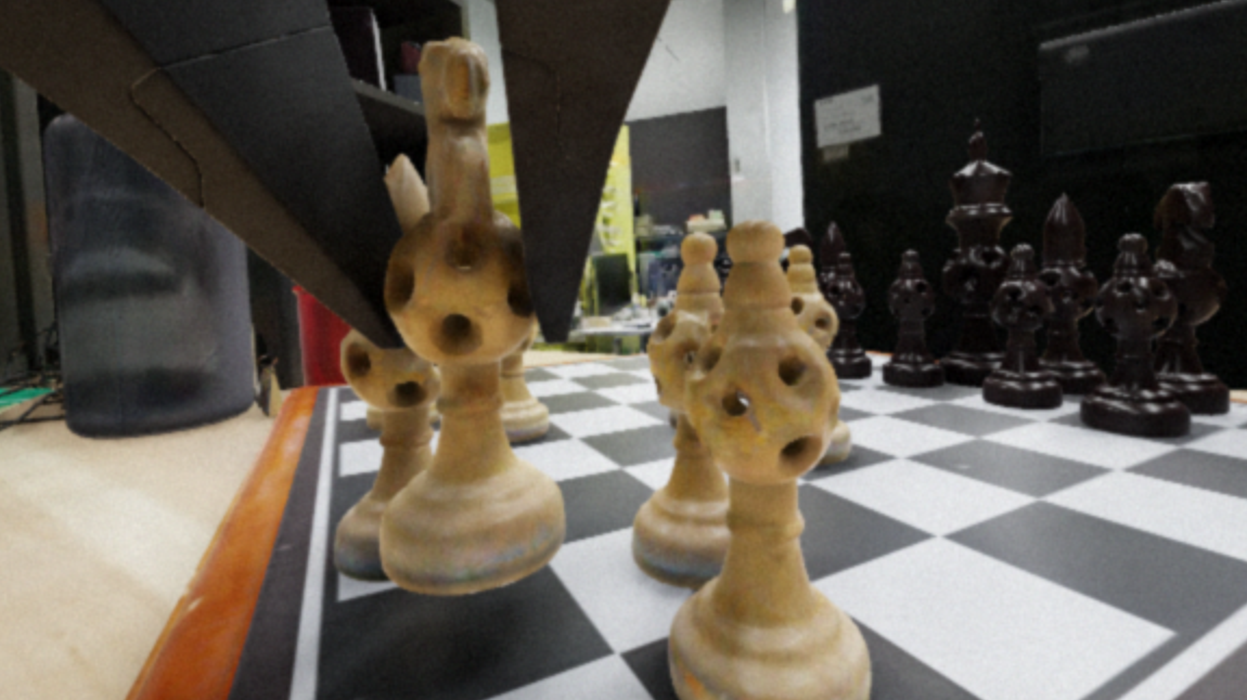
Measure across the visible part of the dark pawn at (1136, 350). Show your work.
Actual size ≈ 7.0 cm
Edge pixels: (1136, 234), (1136, 437)
Apparent size = 437 − 234 = 203 px
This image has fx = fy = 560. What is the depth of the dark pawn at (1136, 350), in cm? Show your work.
Depth = focal length × actual size / apparent size = 560 × 7.0 / 203 = 19.3 cm
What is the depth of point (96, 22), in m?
0.053
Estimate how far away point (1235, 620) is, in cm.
9.2
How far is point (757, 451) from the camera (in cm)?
7.0
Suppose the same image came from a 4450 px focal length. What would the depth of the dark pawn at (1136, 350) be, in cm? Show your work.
Depth = focal length × actual size / apparent size = 4450 × 7.0 / 203 = 153.4 cm
